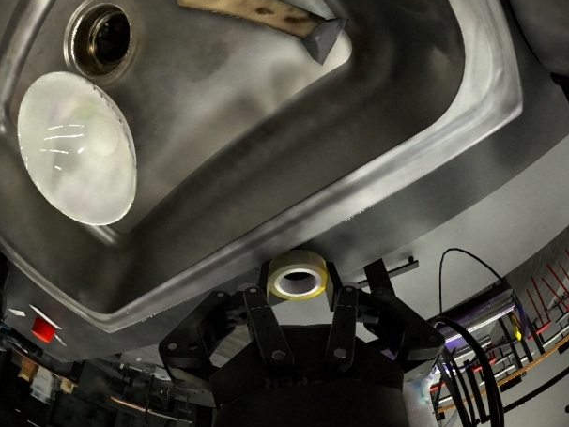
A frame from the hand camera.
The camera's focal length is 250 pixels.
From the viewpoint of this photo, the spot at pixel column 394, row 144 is 0.13 meters away.
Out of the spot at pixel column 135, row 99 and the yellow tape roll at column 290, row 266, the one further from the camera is the spot at pixel column 135, row 99.
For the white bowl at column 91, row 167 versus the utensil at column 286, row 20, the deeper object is the white bowl.
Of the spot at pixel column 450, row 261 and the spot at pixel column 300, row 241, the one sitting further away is the spot at pixel column 450, row 261.
